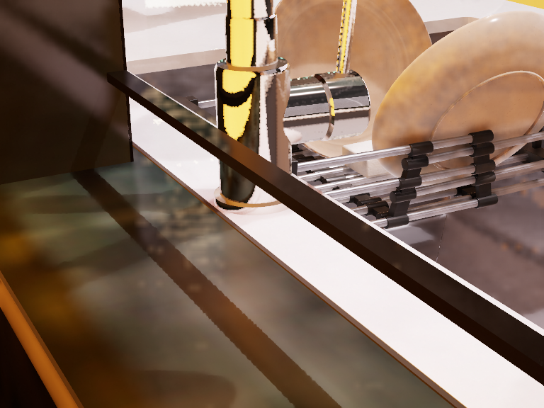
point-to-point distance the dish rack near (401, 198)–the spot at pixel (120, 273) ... 37.7 cm
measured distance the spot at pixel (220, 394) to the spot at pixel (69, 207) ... 23.6 cm
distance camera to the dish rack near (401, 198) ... 86.4 cm
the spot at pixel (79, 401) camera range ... 42.2 cm
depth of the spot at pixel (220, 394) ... 42.8 cm
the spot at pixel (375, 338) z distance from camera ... 46.7 cm
